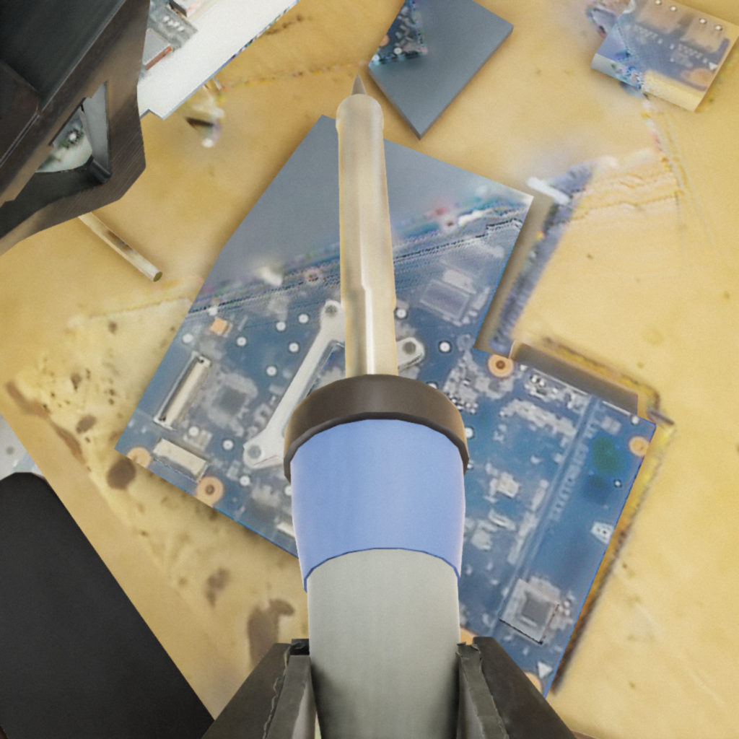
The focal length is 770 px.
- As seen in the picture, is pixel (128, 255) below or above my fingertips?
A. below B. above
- B. above
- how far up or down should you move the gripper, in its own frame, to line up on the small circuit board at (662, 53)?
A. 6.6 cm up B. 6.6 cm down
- A. 6.6 cm up
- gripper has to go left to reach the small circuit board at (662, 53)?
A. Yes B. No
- B. No
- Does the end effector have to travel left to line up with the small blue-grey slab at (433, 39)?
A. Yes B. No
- B. No
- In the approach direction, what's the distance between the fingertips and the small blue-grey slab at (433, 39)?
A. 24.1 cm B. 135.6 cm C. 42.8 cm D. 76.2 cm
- A. 24.1 cm
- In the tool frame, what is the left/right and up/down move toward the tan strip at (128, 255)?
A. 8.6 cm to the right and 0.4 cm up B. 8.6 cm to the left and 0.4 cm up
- B. 8.6 cm to the left and 0.4 cm up
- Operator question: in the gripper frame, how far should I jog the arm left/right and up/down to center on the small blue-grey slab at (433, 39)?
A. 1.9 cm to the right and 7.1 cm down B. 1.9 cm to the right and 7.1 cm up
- B. 1.9 cm to the right and 7.1 cm up
